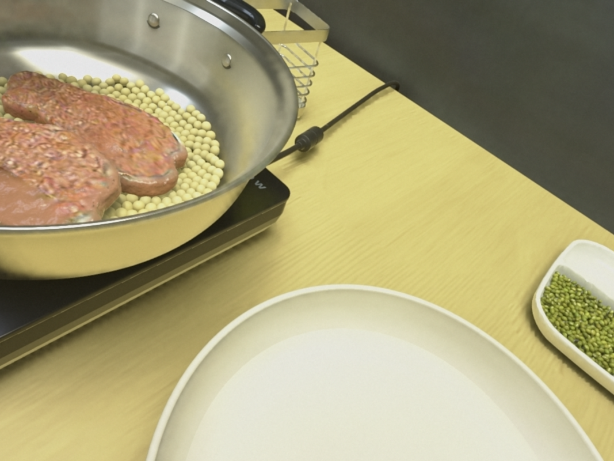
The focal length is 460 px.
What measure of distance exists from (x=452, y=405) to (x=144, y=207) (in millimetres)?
212

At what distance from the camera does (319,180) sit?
44.6cm

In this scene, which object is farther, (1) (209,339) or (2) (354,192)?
(2) (354,192)

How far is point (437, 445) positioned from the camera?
234 mm

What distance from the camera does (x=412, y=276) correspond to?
1.277 ft

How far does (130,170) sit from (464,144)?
436mm

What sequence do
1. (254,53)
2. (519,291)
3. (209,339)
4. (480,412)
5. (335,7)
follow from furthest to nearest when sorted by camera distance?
1. (335,7)
2. (519,291)
3. (254,53)
4. (209,339)
5. (480,412)

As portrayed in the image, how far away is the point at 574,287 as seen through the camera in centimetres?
41.7

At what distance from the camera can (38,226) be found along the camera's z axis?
0.158 metres

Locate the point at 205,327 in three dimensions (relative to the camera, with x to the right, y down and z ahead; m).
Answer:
(-0.068, 0.064, 0.300)

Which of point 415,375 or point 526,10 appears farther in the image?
point 526,10

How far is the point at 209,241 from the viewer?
0.293 m

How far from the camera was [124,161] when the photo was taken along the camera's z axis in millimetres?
283

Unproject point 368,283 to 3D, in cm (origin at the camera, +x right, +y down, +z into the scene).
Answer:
(4.9, 4.2, 37.0)

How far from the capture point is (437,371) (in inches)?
10.34

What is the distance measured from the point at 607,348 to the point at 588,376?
1.21 inches

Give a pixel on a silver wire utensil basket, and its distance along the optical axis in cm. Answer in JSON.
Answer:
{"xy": [286, 5], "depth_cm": 47.7}

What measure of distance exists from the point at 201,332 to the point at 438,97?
20.07 inches
